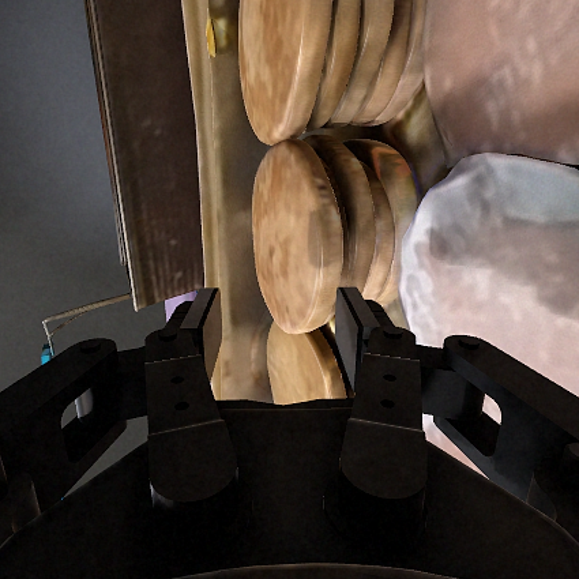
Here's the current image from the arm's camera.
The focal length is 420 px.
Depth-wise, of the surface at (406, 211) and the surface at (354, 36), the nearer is the surface at (354, 36).
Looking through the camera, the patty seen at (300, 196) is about 7.5 in away.
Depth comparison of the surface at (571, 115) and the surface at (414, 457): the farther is the surface at (571, 115).
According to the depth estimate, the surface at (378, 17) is 6.7 in from the camera.
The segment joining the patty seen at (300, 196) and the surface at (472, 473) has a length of 5.6 in.
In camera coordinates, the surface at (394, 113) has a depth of 8.5 in.
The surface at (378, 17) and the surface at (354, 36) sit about 0.4 in from each other.
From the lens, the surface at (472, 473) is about 2.8 in away.
